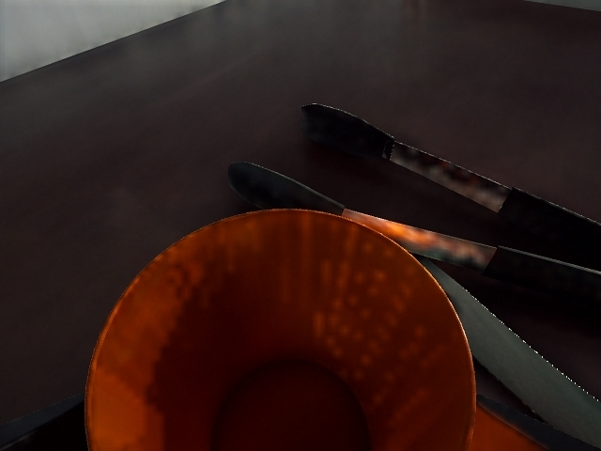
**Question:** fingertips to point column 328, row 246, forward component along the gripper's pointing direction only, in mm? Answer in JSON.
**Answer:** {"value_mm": 23}

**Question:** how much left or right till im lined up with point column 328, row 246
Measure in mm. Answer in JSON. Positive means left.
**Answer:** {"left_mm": -13}

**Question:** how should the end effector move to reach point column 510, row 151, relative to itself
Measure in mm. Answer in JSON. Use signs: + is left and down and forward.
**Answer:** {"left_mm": -162, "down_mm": -88, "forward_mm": 187}

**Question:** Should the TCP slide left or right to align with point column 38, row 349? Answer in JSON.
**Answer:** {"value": "left"}

